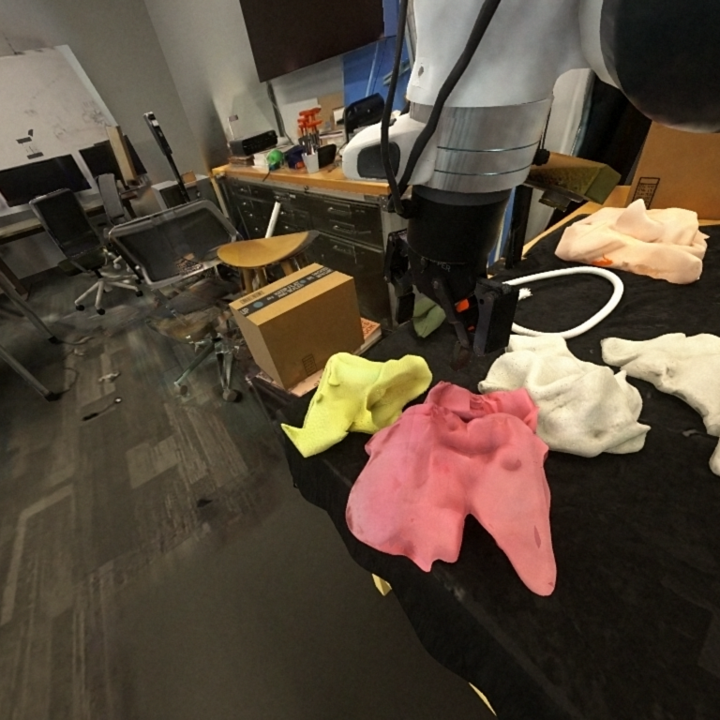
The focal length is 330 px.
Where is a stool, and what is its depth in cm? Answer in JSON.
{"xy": [276, 253], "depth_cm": 143.2}
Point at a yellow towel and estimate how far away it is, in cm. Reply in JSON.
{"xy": [372, 410], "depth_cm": 48.0}
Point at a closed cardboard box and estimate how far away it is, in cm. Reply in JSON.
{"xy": [324, 318], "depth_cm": 102.5}
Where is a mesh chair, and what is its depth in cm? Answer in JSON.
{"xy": [177, 232], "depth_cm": 146.0}
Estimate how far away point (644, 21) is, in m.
0.113
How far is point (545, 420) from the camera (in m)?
0.396
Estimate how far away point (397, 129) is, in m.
0.220
